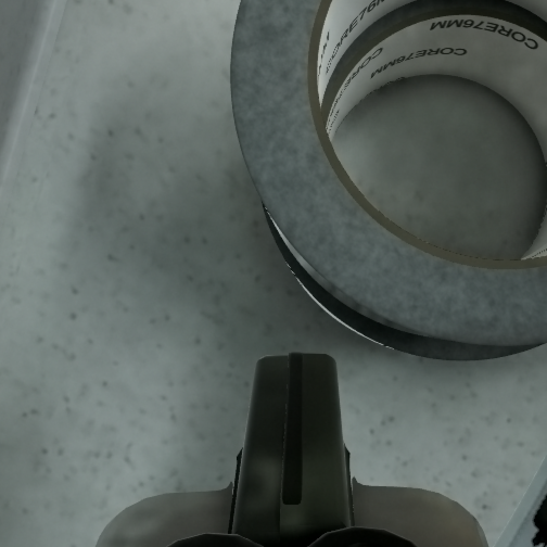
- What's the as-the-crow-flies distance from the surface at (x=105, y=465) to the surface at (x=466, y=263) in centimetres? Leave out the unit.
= 15.7
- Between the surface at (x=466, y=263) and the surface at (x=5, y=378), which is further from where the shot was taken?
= surface at (x=5, y=378)
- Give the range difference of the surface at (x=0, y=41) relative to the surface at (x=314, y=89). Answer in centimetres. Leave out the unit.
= 8.6
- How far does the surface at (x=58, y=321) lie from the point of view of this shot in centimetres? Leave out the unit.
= 25.5
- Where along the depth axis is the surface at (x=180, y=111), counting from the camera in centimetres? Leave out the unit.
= 25.6
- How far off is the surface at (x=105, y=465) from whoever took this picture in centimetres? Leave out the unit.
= 25.1
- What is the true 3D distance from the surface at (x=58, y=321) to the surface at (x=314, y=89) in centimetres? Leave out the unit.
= 14.3
